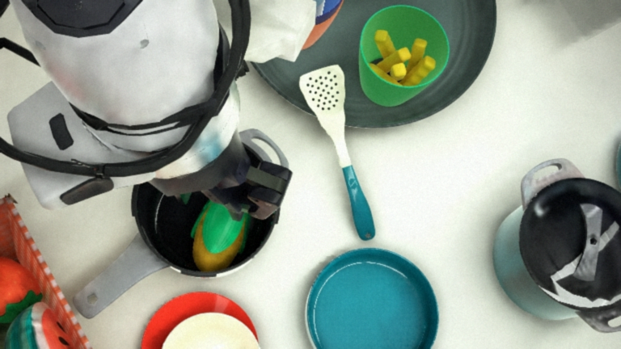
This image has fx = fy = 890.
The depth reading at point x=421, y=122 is 837 millimeters.
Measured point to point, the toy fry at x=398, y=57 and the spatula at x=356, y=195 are 127 millimeters apart.
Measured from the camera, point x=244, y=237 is 751 millimeters away.
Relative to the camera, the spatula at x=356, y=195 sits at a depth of 786 millimeters.
